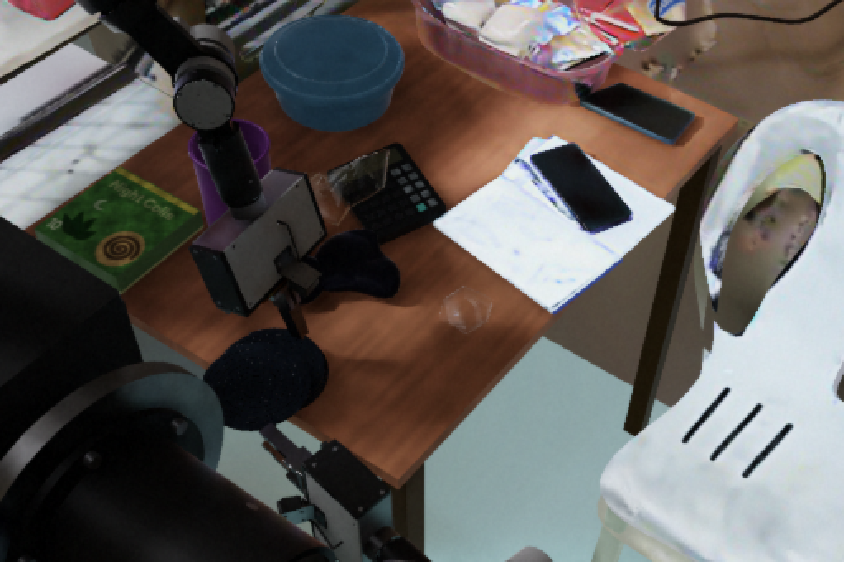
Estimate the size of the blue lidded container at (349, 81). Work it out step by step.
Actual size ≈ 18.6 cm
Edges: (262, 73), (403, 73)
Size in the image = 403 − 262 = 141 px
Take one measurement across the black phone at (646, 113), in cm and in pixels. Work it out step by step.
Actual size ≈ 14.3 cm
Edges: (596, 91), (685, 130)
Size in the image = √((685 − 596)² + (130 − 91)²) = 97 px
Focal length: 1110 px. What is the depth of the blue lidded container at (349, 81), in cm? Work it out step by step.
Depth = focal length × actual size / size in the image = 1110 × 18.6 / 141 = 146.4 cm
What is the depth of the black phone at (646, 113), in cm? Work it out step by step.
Depth = focal length × actual size / size in the image = 1110 × 14.3 / 97 = 163.6 cm
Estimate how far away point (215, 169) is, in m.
1.072
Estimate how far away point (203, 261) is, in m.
1.101
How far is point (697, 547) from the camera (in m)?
1.518
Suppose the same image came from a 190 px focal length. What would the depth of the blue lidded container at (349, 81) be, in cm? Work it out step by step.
Depth = focal length × actual size / size in the image = 190 × 18.6 / 141 = 25.1 cm
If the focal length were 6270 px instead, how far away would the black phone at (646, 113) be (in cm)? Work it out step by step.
Depth = focal length × actual size / size in the image = 6270 × 14.3 / 97 = 924.3 cm
